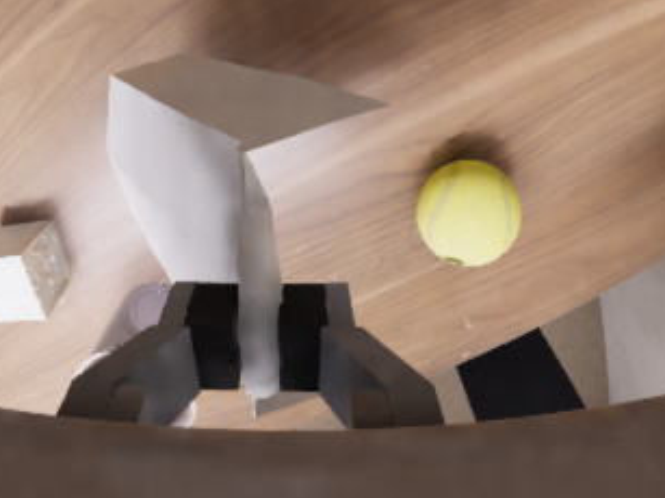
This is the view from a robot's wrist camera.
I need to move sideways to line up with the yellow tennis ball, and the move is 10.2 centimetres to the right.
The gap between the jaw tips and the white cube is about 24.8 centimetres.
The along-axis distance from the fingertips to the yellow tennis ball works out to 14.6 centimetres.
